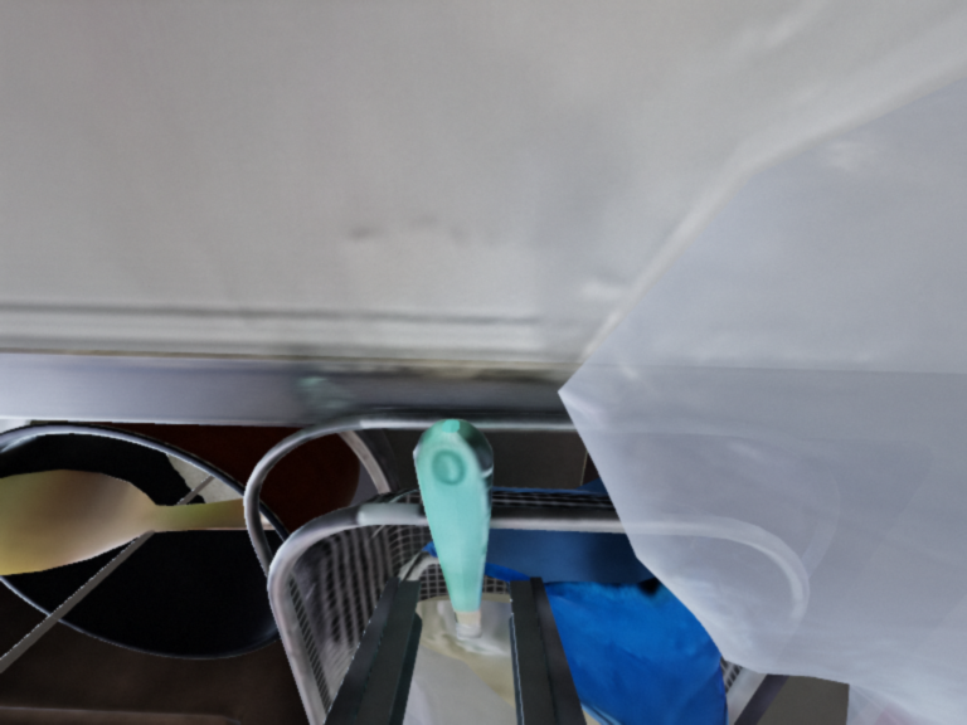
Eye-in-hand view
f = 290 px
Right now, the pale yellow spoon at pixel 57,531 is 303 millimetres from the gripper tips.
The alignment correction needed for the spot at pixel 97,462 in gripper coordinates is 342 millimetres to the left and 23 millimetres down.
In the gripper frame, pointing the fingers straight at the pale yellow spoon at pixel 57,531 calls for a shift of 287 millimetres to the left and 41 millimetres down.
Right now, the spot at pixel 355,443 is 160 millimetres from the gripper tips.
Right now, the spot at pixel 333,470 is 208 millimetres from the gripper tips.
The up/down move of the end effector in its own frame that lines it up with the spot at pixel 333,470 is 33 millimetres down.
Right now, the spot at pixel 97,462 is 375 millimetres from the gripper tips.
